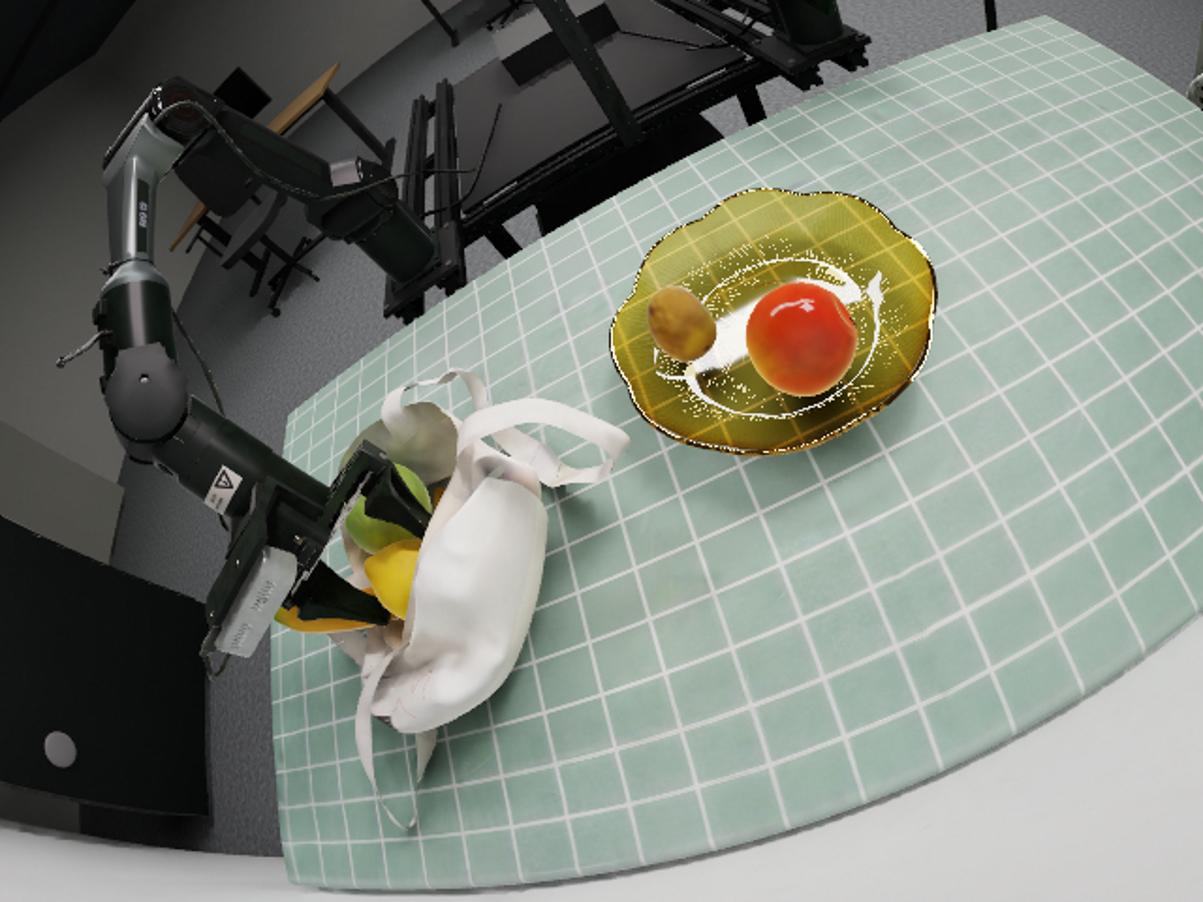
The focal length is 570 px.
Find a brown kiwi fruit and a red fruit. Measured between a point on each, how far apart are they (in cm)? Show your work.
Brown kiwi fruit: at (692, 324), depth ≈ 39.9 cm
Red fruit: at (794, 327), depth ≈ 32.4 cm
Difference in the image plane ≈ 5.3 cm
Depth difference = 39.9 − 32.4 = 7.5 cm
Straight-line distance = √(difference in the image plane² + depth difference²) = √(5.3² + 7.5²) = 9.2 cm
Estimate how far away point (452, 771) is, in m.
0.381
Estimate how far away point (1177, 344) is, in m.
0.253
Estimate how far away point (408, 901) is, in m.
0.315
